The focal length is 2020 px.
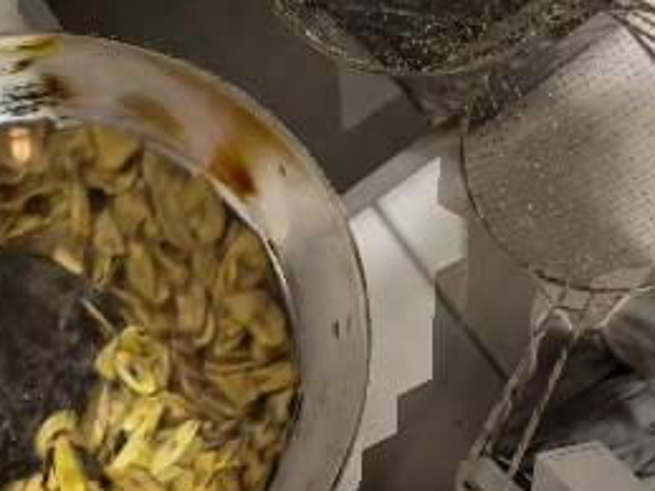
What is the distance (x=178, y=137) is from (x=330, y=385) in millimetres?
271

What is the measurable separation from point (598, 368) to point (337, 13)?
1.506 feet

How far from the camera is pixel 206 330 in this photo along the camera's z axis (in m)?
1.720

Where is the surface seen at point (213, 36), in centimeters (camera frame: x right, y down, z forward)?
(-11.2, -20.6, 200.8)

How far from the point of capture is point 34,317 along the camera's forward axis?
1.751 m

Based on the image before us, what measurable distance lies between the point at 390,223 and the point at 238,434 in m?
0.328

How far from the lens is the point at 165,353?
1.715 metres

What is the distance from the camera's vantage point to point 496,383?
6.108 feet

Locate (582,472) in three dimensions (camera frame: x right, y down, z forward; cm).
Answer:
(14.7, 13.0, 115.5)

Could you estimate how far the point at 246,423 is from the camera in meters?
1.688

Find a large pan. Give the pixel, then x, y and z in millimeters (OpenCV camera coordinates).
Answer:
[309, 472], at (-14, 184, 1648)

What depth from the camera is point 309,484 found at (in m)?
1.636

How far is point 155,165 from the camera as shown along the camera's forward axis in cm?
178.2

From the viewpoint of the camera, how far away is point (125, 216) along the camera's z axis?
1.763 meters

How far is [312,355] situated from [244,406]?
0.072 meters
